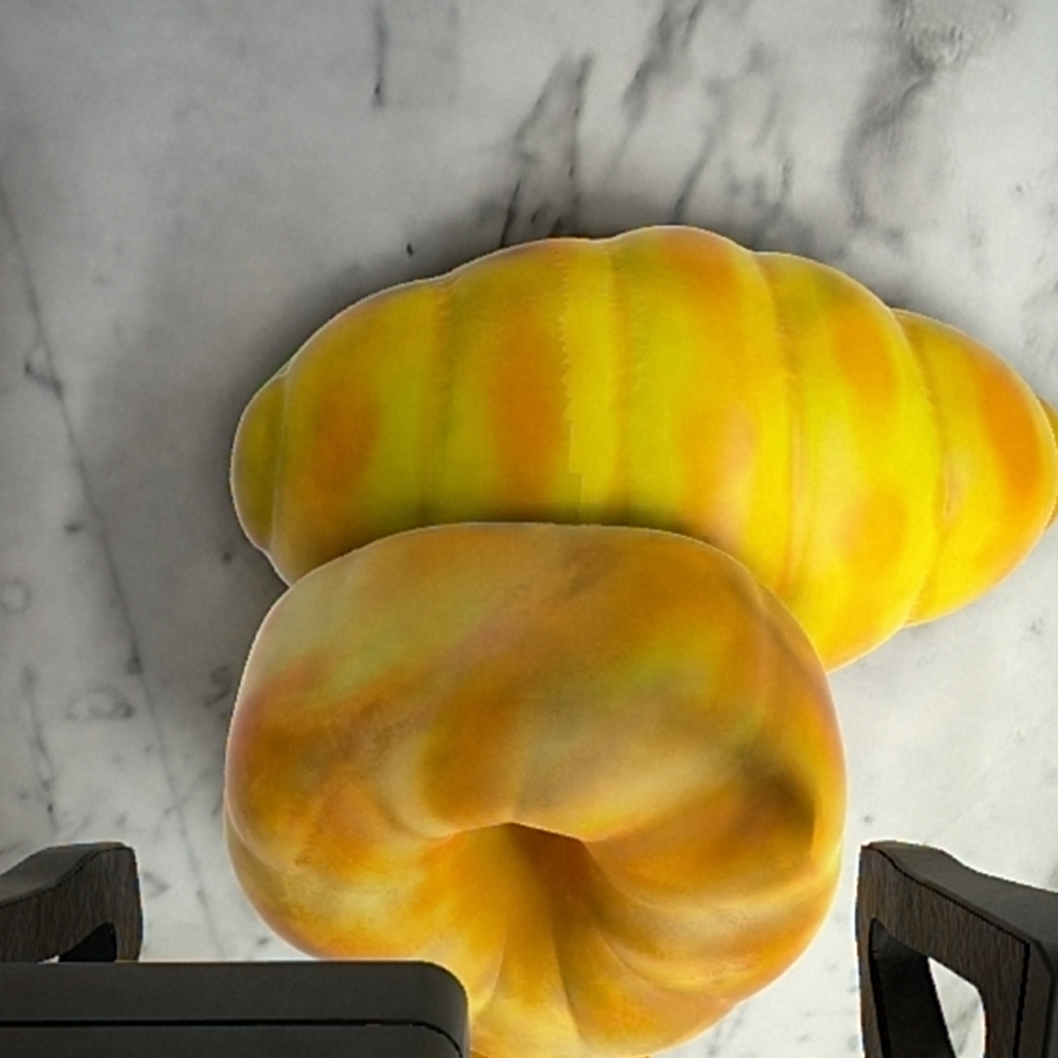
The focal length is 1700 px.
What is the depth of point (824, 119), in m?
0.261
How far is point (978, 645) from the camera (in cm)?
29.5
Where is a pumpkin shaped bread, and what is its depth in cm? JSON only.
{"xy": [651, 762], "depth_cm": 21.8}
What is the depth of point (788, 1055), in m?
0.318
